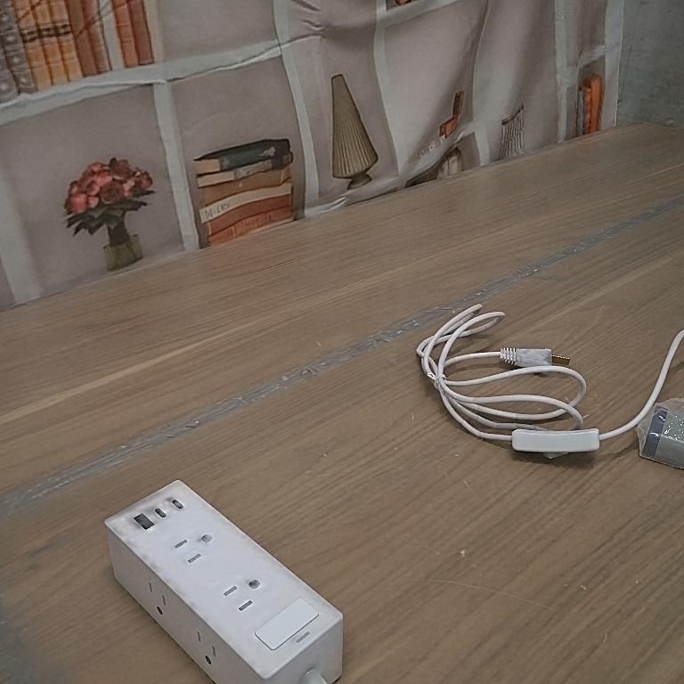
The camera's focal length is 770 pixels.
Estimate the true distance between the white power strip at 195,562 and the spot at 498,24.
They're about 949 mm apart.
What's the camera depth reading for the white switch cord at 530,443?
The camera is 552 mm from the white switch cord at 530,443.
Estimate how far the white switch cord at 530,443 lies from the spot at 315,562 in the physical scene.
Around 180 mm.
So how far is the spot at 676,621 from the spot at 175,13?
That's roughly 663 mm.
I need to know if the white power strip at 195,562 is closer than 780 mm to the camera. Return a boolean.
True
